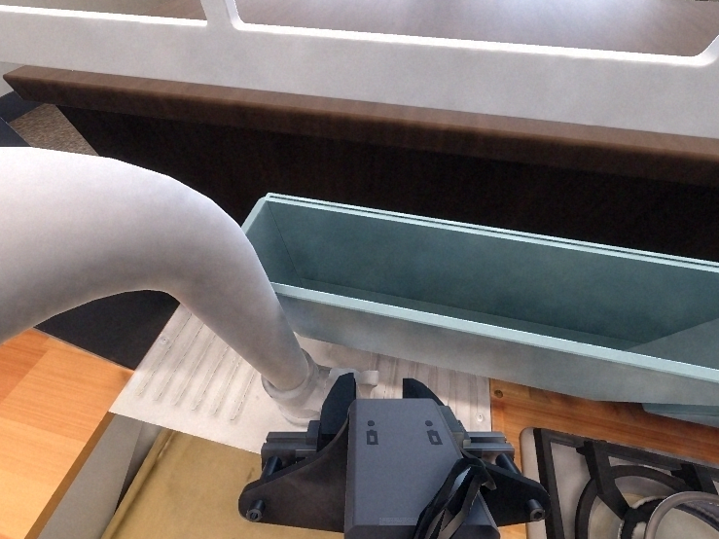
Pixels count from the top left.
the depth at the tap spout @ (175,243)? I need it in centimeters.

~5.2 cm.

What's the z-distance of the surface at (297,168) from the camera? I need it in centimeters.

~30.0 cm.

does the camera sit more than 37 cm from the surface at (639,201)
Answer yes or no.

No.

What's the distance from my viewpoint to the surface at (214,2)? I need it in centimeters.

~7.9 cm.

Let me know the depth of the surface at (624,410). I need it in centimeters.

~23.5 cm.

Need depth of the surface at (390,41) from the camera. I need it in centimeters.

~7.8 cm.

